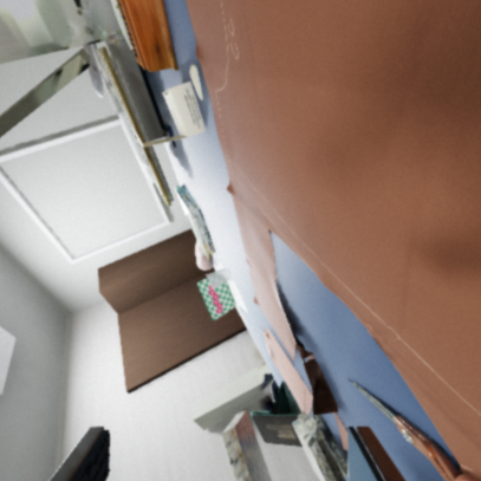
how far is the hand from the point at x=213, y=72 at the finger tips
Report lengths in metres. 0.407 m
